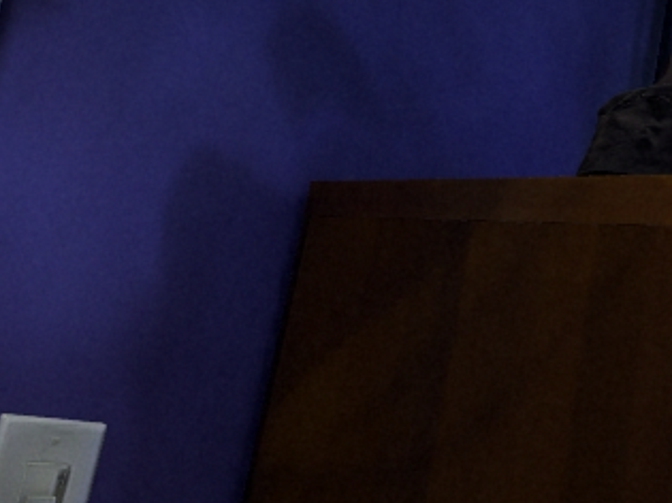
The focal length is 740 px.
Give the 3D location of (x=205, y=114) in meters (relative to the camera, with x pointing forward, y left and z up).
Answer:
(0.590, 0.106, 0.112)

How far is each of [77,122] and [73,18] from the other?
72mm

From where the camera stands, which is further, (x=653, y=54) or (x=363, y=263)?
(x=653, y=54)

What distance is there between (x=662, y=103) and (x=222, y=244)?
34.7cm

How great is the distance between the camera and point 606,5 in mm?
1172

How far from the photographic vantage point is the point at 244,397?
639 mm

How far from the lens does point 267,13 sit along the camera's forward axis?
63.5cm

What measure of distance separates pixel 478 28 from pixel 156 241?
525mm

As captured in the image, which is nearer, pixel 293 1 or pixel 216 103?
pixel 216 103

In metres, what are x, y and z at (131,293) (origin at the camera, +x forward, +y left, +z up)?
(0.547, 0.154, -0.031)

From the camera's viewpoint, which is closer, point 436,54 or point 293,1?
point 293,1

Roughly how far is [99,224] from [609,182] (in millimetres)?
349

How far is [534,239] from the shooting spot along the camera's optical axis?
50.9 cm

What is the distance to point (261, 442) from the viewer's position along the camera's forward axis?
621 millimetres

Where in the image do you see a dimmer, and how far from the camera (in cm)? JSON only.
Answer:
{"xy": [39, 467], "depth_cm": 48.7}

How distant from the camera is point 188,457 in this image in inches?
23.50

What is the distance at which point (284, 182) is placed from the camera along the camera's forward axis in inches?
26.05

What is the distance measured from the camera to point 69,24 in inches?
19.53
